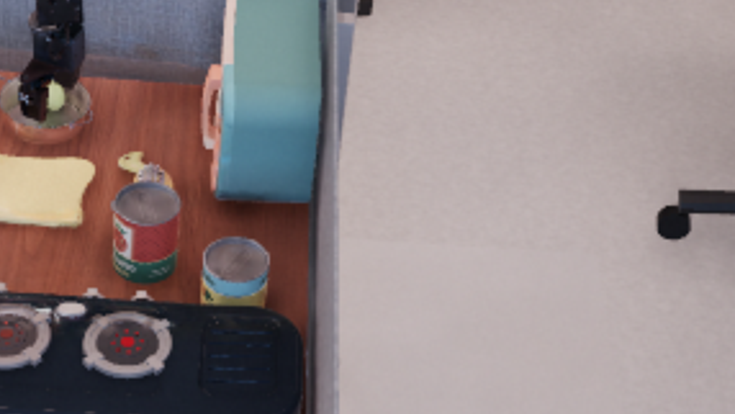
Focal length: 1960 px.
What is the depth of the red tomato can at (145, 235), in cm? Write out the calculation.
True size ~ 10.5 cm
Edges: (145, 180), (145, 285)
Size in the image = 285 - 180 = 105 px
Distance from the camera = focal length * true size / size in the image = 1960 * 10.5 / 105 = 196.0 cm
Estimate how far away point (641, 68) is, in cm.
361.4
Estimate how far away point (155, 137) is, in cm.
216.5
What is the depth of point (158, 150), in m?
2.148
